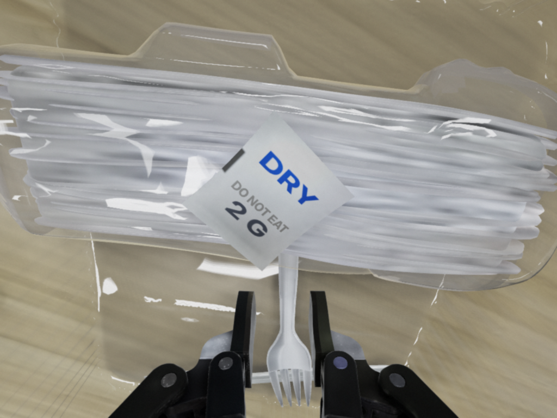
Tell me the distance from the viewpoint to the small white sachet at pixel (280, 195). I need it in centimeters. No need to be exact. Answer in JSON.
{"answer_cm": 10}

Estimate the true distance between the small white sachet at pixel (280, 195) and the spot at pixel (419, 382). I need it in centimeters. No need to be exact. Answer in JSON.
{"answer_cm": 8}

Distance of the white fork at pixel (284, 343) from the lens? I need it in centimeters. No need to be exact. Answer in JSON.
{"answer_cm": 18}

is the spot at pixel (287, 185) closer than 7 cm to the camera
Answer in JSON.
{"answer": false}

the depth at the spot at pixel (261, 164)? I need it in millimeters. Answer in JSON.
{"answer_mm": 98}

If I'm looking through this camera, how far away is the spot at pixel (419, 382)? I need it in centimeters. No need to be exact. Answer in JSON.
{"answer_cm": 10}

